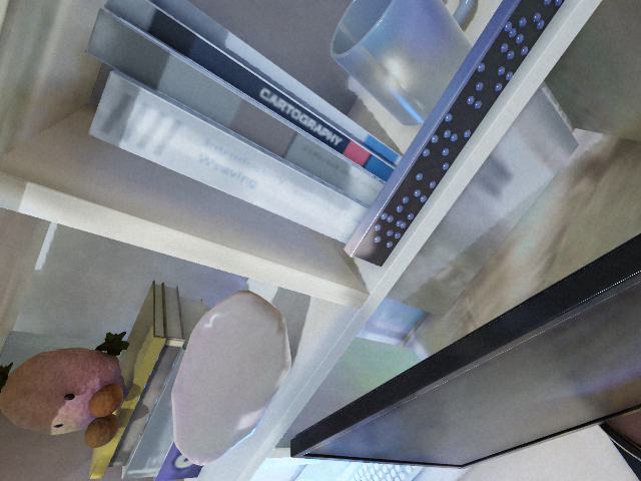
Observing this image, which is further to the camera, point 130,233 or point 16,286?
point 16,286

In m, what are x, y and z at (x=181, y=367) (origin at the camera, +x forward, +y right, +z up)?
(0.278, -0.122, -0.111)

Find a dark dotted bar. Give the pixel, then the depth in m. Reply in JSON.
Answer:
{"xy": [372, 245], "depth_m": 0.262}

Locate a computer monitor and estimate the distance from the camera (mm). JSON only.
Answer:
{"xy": [568, 341], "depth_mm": 213}

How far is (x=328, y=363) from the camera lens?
30.6 cm

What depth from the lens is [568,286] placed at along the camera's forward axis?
0.183m

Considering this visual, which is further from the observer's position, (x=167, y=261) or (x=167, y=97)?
(x=167, y=261)

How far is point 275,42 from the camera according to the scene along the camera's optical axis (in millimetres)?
347

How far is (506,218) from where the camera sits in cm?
64.7

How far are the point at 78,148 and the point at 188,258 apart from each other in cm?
10.8

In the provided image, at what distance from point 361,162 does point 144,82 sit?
0.520 ft

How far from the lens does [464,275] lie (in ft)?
2.252

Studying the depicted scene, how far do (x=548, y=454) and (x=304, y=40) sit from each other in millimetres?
725

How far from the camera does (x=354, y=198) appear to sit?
274 millimetres

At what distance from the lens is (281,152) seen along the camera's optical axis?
8.85 inches

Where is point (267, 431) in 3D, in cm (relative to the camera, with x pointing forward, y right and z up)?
(33.4, -5.6, -20.1)

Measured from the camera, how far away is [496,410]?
0.302 meters

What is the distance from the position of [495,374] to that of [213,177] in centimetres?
24.9

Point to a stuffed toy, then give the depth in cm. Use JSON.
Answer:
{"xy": [37, 394], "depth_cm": 28.2}

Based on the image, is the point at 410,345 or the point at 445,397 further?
the point at 410,345

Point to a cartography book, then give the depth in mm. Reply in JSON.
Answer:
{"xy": [352, 149], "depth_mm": 253}
